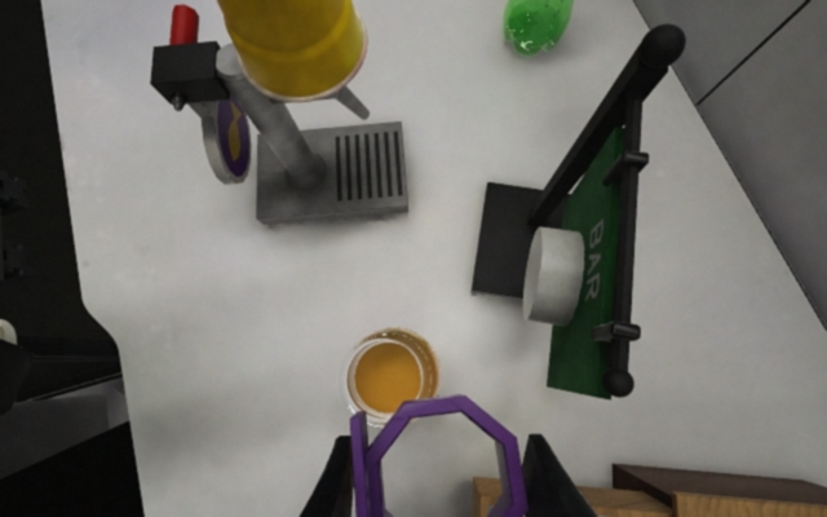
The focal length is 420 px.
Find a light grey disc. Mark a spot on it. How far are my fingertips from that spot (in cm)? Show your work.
Where the fingertips would meet: pixel (438, 457), depth ≈ 12.7 cm
Light grey disc: pixel (558, 266), depth ≈ 21.6 cm
Forward = object depth − fingertip depth = 21.6 − 12.7 = 8.9 cm
Right of the fingertips ≈ 6.8 cm
Down from the fingertips ≈ -5.6 cm
Straight-line distance = √(forward² + right² + down²) = √(8.9² + 6.8² + (-5.6)²) = 12.5 cm
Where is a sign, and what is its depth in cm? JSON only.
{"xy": [604, 332], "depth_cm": 16.3}
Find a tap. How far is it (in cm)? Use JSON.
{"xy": [345, 188], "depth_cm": 37.2}
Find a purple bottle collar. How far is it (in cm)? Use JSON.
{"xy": [365, 494], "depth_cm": 10.8}
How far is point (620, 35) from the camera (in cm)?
42.2
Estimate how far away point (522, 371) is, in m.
0.347
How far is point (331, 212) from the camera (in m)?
0.368
